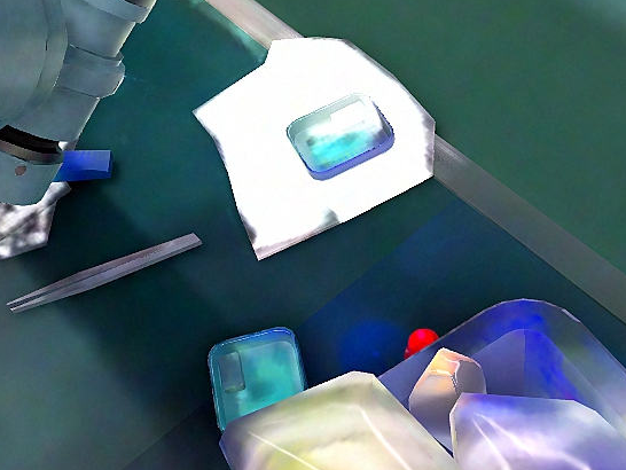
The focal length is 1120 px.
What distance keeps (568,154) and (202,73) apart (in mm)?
191

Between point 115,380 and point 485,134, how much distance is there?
0.202 meters

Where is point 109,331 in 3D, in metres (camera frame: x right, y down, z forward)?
(-0.089, 0.042, 0.495)

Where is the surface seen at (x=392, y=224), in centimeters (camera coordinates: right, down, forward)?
(3.5, -0.5, 50.2)

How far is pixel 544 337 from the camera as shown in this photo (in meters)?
0.412

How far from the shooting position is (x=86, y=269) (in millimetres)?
513

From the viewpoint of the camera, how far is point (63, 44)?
1.098ft

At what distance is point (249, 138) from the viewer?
54.3cm

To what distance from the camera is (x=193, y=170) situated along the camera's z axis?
0.541 meters

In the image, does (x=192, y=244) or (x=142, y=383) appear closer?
(x=142, y=383)

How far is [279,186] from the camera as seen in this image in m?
0.522

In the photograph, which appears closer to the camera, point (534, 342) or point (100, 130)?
point (534, 342)

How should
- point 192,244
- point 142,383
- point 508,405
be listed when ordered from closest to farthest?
point 508,405, point 142,383, point 192,244

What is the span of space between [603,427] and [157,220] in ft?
0.778

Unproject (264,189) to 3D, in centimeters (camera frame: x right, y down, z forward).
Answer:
(-2.3, -2.1, 52.3)

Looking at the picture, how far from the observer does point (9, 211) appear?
542 mm

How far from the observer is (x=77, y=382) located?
0.483 metres

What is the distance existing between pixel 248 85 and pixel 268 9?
0.198 feet

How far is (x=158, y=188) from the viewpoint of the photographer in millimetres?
538

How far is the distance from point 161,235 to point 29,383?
0.089 m

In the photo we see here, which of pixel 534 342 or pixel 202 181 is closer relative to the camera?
pixel 534 342

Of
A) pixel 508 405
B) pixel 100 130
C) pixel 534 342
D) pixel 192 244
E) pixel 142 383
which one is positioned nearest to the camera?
pixel 508 405

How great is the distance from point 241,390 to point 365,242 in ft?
0.286
